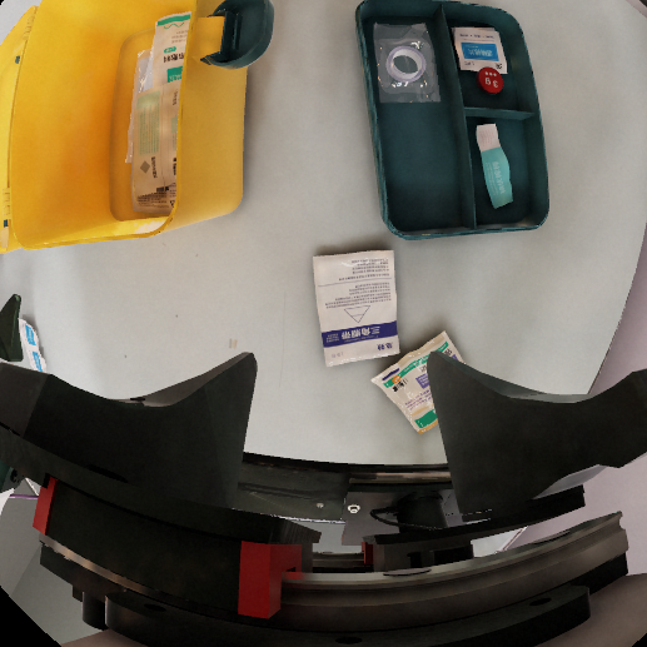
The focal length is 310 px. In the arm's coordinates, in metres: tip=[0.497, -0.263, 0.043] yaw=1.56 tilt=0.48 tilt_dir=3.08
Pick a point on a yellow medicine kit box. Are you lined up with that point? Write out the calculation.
Yellow medicine kit box: at (70, 135)
Where the gripper would land: (338, 276)
Error right in the picture ≈ -0.228 m
Error up in the picture ≈ 0.145 m
Picture right, in the arm's axes = (cos(yaw), sin(yaw)) = (cos(1.56), sin(1.56)) = (0.011, 1.000)
Picture up, in the arm's axes = (-sin(yaw), cos(yaw)) = (-1.000, 0.011)
Move = error right · picture right + error up · picture up = -0.228 · (0.011, 1.000) + 0.145 · (-1.000, 0.011) = (-0.148, -0.226) m
Goal = tip + move = (0.497, -0.263) + (-0.148, -0.226) = (0.349, -0.489) m
Length of the move = √((-0.148)² + (-0.226)²) = 0.270 m
Lined up (within 0.02 m)? 0.270 ≥ 0.02, so no
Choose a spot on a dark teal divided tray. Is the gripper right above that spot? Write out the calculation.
Dark teal divided tray: at (413, 199)
Where the gripper would land: (338, 276)
Error right in the picture ≈ 0.064 m
Error up in the picture ≈ 0.067 m
Picture right, in the arm's axes = (cos(yaw), sin(yaw)) = (cos(1.56), sin(1.56)) = (0.011, 1.000)
Picture up, in the arm's axes = (-sin(yaw), cos(yaw)) = (-1.000, 0.011)
Move = error right · picture right + error up · picture up = 0.064 · (0.011, 1.000) + 0.067 · (-1.000, 0.011) = (-0.066, 0.065) m
Goal = tip + move = (0.497, -0.263) + (-0.066, 0.065) = (0.431, -0.198) m
Length of the move = √((-0.066)² + 0.065²) = 0.093 m
Lined up (within 0.02 m)? 0.093 ≥ 0.02, so no
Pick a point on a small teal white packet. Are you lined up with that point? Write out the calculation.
Small teal white packet: at (498, 183)
Where the gripper would land: (338, 276)
Error right in the picture ≈ 0.143 m
Error up in the picture ≈ 0.087 m
Picture right, in the arm's axes = (cos(yaw), sin(yaw)) = (cos(1.56), sin(1.56)) = (0.011, 1.000)
Picture up, in the arm's axes = (-sin(yaw), cos(yaw)) = (-1.000, 0.011)
Move = error right · picture right + error up · picture up = 0.143 · (0.011, 1.000) + 0.087 · (-1.000, 0.011) = (-0.085, 0.144) m
Goal = tip + move = (0.497, -0.263) + (-0.085, 0.144) = (0.412, -0.119) m
Length of the move = √((-0.085)² + 0.144²) = 0.167 m
Lined up (within 0.02 m)? 0.167 ≥ 0.02, so no
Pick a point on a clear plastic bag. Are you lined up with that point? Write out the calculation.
Clear plastic bag: at (399, 69)
Where the gripper would land: (338, 276)
Error right in the picture ≈ 0.050 m
Error up in the picture ≈ 0.178 m
Picture right, in the arm's axes = (cos(yaw), sin(yaw)) = (cos(1.56), sin(1.56)) = (0.011, 1.000)
Picture up, in the arm's axes = (-sin(yaw), cos(yaw)) = (-1.000, 0.011)
Move = error right · picture right + error up · picture up = 0.050 · (0.011, 1.000) + 0.178 · (-1.000, 0.011) = (-0.177, 0.052) m
Goal = tip + move = (0.497, -0.263) + (-0.177, 0.052) = (0.320, -0.211) m
Length of the move = √((-0.177)² + 0.052²) = 0.184 m
Lined up (within 0.02 m)? 0.184 ≥ 0.02, so no
